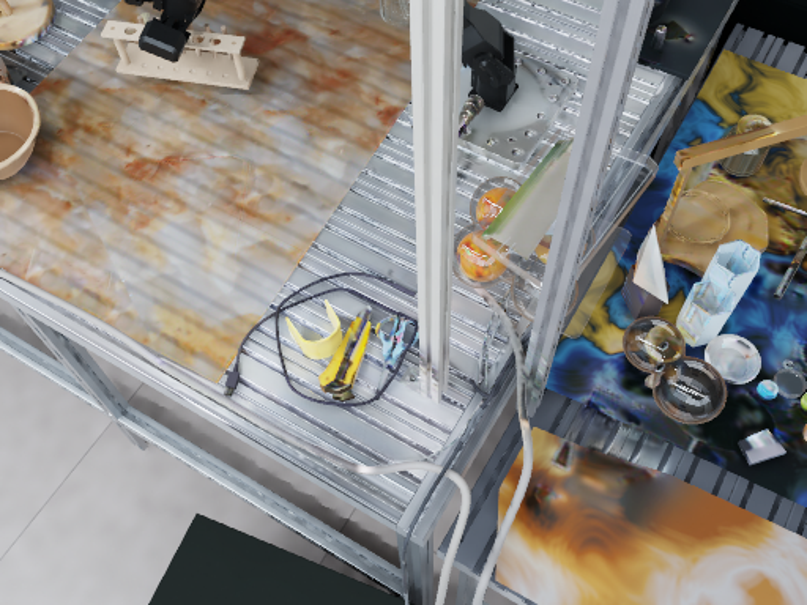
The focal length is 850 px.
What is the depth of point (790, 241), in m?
1.413
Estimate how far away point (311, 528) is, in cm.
167.3
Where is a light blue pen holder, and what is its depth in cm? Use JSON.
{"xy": [708, 317], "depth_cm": 124.1}
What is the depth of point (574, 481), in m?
1.223
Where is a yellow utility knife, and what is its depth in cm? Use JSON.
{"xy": [344, 378], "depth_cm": 118.1}
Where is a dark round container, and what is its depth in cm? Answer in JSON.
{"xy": [697, 397], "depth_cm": 118.7}
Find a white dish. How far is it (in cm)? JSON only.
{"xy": [725, 358], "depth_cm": 130.8}
